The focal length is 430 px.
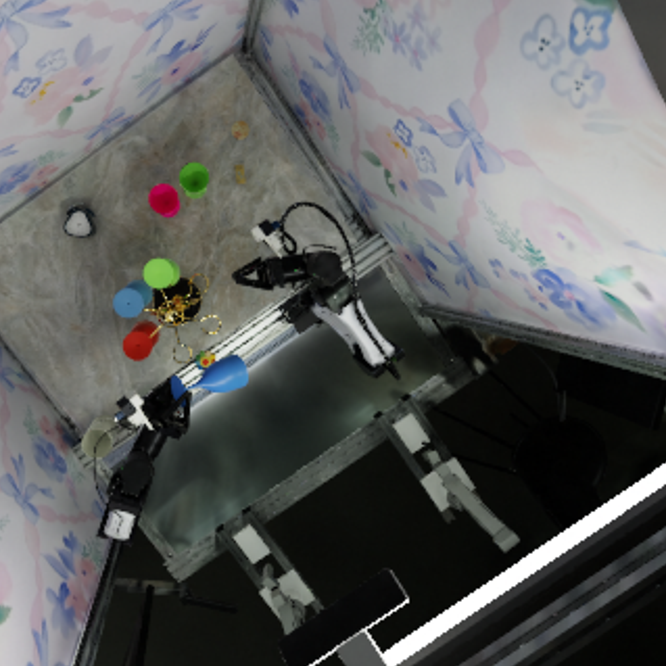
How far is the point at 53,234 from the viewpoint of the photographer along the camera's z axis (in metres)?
1.132

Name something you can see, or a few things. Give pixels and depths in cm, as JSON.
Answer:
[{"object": "gold wine glass rack", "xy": [174, 310], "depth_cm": 102.2}]

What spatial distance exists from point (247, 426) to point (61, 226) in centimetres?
88.7

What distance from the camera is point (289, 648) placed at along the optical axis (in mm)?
551

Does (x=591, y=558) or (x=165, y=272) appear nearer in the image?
(x=591, y=558)

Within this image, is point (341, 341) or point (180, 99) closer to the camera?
point (180, 99)

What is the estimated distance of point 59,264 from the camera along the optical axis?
45.46 inches

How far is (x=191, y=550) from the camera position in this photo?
147.3 centimetres

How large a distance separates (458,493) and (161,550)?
0.967 meters

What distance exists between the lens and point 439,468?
1437 millimetres

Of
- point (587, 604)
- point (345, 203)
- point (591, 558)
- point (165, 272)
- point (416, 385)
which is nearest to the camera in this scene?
point (587, 604)

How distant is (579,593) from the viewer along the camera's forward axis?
59.9 cm

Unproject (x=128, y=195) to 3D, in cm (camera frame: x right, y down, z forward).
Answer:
(-62.9, -43.1, 118.2)

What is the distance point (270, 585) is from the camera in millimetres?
1393

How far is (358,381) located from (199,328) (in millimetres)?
560

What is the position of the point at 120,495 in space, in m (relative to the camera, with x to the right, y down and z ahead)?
(-0.449, 0.342, 0.852)

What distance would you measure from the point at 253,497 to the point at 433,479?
1.976ft

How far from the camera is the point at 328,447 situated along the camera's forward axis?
154.0 cm
